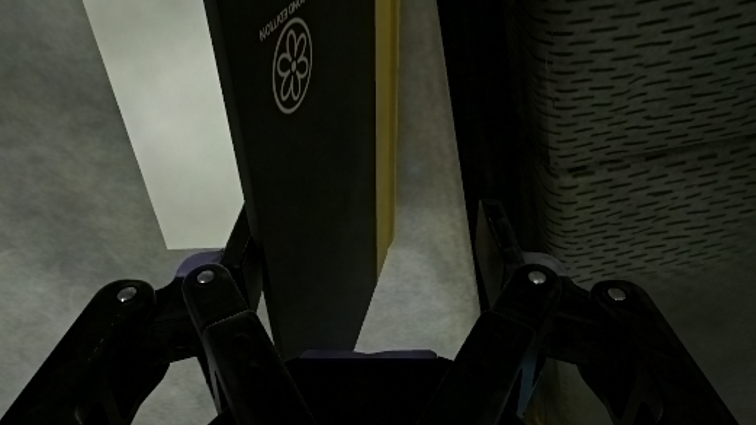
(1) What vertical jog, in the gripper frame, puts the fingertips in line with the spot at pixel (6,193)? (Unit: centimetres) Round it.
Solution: down: 10
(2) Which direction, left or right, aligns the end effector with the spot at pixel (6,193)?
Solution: left
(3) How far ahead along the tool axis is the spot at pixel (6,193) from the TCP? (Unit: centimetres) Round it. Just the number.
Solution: 17
